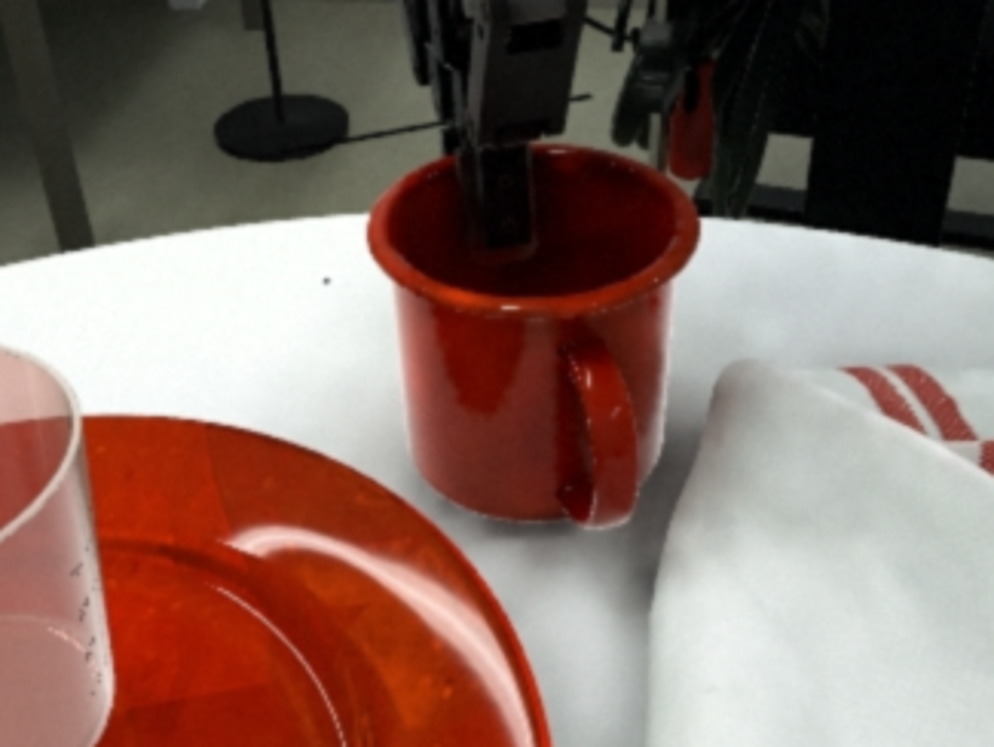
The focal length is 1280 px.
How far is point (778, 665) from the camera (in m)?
0.30
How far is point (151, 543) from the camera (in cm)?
34.3
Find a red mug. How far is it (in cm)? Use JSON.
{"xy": [515, 378], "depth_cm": 33.8}
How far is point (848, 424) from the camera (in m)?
0.33
